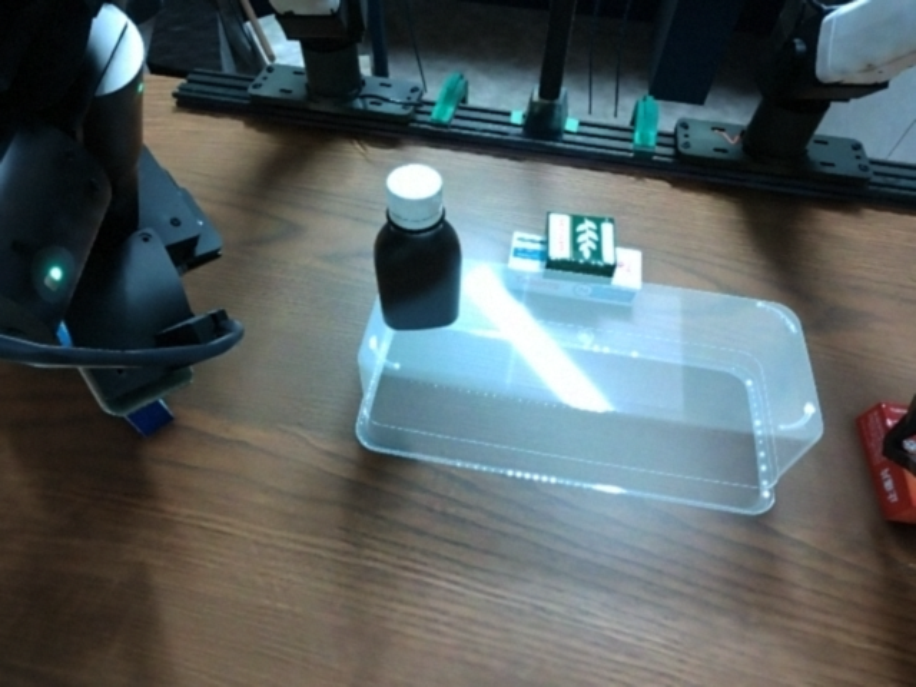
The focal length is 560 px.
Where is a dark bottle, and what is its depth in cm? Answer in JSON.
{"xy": [418, 259], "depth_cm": 31.9}
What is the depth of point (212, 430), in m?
0.445
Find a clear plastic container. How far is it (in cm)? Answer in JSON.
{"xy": [693, 378], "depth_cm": 36.2}
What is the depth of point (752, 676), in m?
0.352
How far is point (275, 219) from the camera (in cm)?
58.7
